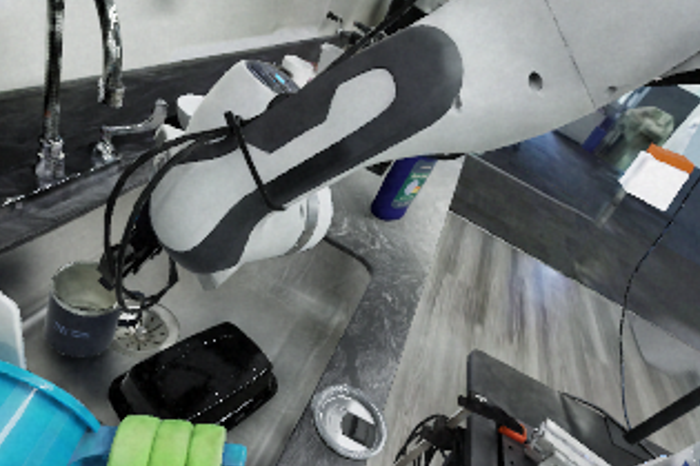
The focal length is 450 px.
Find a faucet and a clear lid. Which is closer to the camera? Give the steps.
Faucet: at (112, 32), depth ≈ 41.1 cm
Clear lid: at (358, 427), depth ≈ 50.0 cm
Compare the depths: 41.1 < 50.0
Answer: faucet
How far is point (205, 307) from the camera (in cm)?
76.8
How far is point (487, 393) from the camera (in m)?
0.732
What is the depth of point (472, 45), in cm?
25.8
